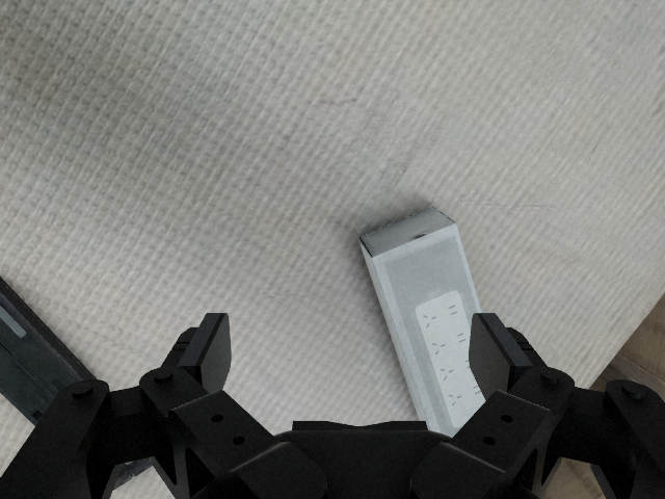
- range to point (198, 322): 17 inches
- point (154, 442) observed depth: 5 inches
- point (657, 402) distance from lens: 5 inches
